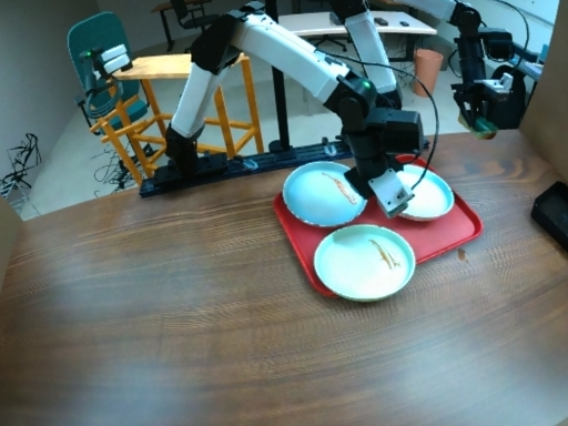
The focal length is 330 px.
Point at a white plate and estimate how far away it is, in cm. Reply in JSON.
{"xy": [359, 262], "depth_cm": 60.3}
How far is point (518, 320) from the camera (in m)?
0.503
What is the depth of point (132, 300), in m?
0.608
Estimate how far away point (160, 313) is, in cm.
58.6
